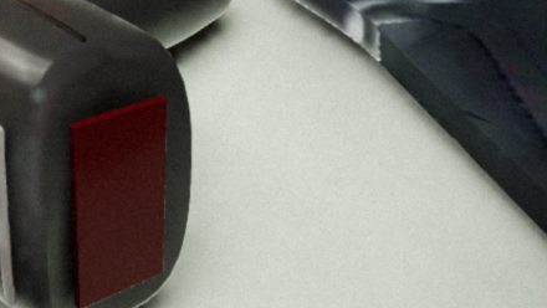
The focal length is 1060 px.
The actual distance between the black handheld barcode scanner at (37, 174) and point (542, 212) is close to 13.1 cm.
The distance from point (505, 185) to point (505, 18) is 6.1 cm.
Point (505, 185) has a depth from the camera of 27.4 cm.
